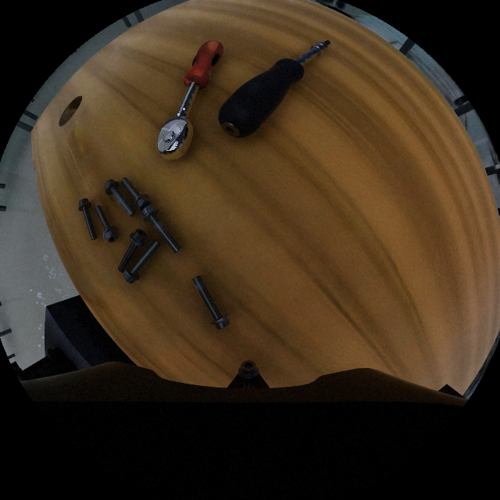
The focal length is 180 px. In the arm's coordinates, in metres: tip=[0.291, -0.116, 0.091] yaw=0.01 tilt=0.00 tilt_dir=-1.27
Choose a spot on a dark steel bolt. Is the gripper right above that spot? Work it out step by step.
Dark steel bolt: pixel (86, 203)
Where the gripper would land: (247, 364)
Error right in the image ~ -0.133 m
Error up in the image ~ 0.125 m
Image right, in the arm's axes = (cos(yaw), sin(yaw)) = (cos(0.01), sin(0.01)) = (1.000, 0.010)
Image up, in the arm's axes = (-sin(yaw), cos(yaw)) = (-0.010, 1.000)
Move = error right * image right + error up * image up = -0.133 * (1.000, 0.010) + 0.125 * (-0.010, 1.000) = (-0.134, 0.124) m
Target = tip + move = (0.291, -0.116) + (-0.134, 0.124) = (0.157, 0.008) m
Length of the move = sqrt((-0.134)**2 + 0.124**2) = 0.183 m
Lined up (within 0.02 m)? 0.183 >= 0.02, so no
